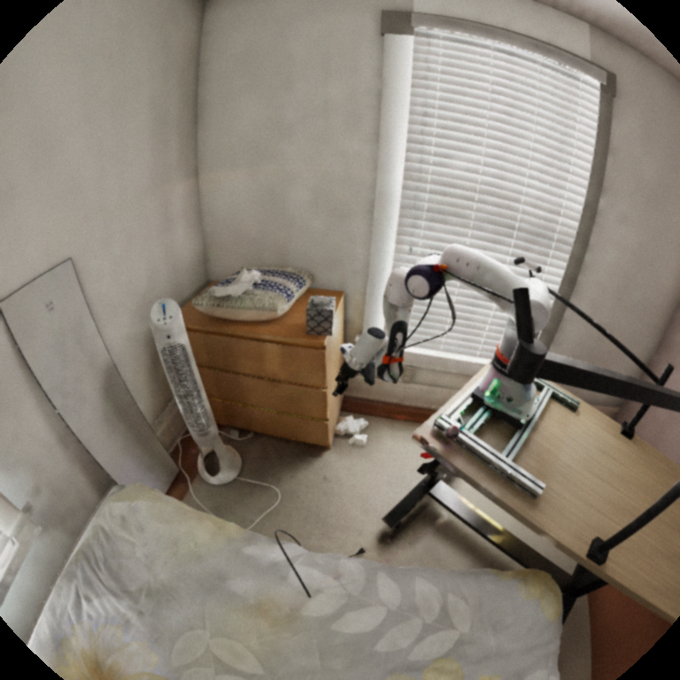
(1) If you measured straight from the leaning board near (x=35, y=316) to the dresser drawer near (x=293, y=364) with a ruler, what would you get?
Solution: About 106.5 centimetres.
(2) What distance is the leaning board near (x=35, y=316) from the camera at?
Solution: About 63.3 centimetres.
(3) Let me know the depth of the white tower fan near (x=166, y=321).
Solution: About 93.8 centimetres.
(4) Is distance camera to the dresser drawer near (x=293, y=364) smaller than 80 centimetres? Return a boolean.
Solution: False
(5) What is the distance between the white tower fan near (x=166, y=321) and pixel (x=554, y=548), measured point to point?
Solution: About 211.4 centimetres.
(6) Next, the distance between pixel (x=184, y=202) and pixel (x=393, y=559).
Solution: About 204.6 centimetres.
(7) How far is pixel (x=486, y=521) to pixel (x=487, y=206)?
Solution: About 146.2 centimetres.
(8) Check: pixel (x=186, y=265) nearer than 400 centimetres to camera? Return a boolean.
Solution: True
